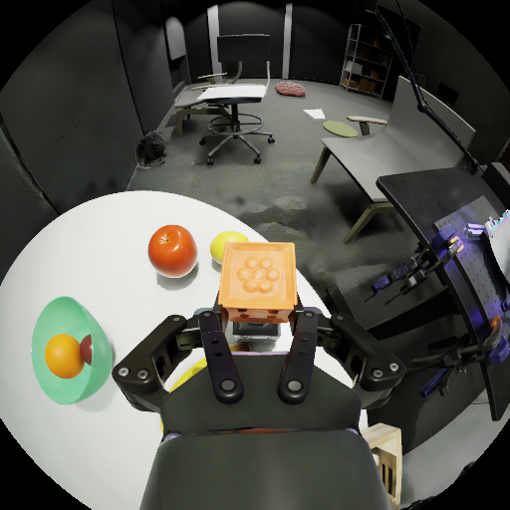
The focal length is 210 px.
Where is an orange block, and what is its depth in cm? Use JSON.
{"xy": [260, 267], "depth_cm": 15.2}
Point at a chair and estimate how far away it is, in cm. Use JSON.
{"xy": [234, 109], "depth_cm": 143.5}
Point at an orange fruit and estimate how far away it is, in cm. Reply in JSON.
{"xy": [70, 359], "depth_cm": 18.1}
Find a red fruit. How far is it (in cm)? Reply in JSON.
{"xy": [180, 258], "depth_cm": 26.3}
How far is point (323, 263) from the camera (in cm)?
117.1
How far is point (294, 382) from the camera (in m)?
0.069
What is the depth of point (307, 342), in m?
0.091
